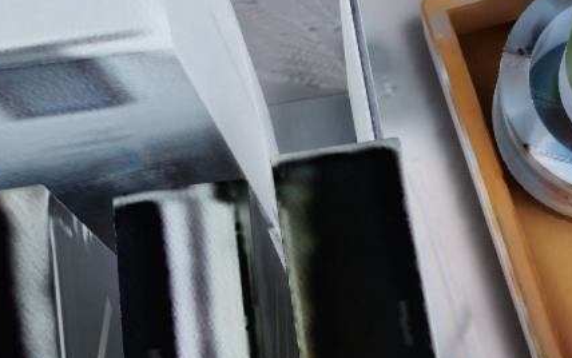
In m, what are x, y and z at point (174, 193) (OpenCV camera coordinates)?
(-0.018, 0.002, 0.174)

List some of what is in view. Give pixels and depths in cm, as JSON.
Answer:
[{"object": "black product box", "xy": [369, 259], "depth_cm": 16.7}]

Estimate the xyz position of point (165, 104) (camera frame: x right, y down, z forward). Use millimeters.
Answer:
(-21, -13, 184)

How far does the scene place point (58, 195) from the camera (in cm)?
21.8

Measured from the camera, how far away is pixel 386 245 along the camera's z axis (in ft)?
0.55

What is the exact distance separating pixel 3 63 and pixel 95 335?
0.05 m

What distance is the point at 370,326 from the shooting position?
16.3 cm

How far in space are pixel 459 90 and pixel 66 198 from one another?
0.15m

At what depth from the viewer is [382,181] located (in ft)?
0.56

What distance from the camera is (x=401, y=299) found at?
6.46 inches

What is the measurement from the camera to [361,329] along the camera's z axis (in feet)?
0.54

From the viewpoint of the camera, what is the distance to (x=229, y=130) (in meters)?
0.21

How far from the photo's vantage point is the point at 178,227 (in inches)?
6.77
